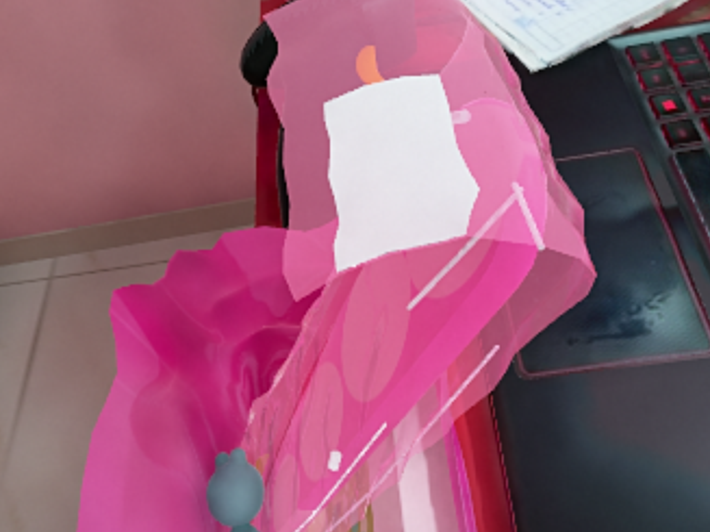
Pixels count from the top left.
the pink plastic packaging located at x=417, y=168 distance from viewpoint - 85 mm
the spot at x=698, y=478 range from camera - 233 mm
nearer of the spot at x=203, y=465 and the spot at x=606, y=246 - the spot at x=203, y=465
